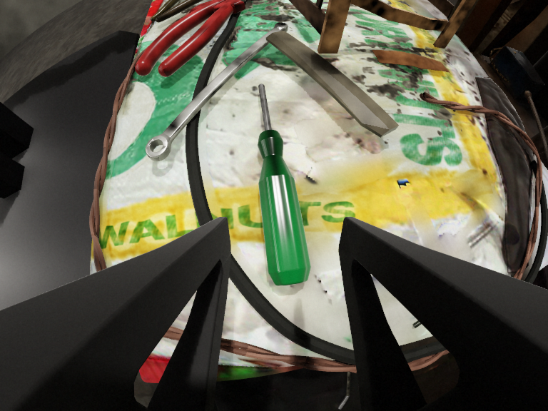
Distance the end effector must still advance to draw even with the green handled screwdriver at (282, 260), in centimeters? About 3.3 centimeters
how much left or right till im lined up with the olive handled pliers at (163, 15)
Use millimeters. Left by 137 millimeters
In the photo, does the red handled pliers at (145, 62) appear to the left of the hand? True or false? True
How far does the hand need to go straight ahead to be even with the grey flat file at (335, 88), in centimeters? About 12.2 centimeters
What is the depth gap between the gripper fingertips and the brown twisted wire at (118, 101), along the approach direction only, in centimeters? About 14.1 centimeters
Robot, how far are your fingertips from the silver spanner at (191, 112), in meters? About 0.132 meters
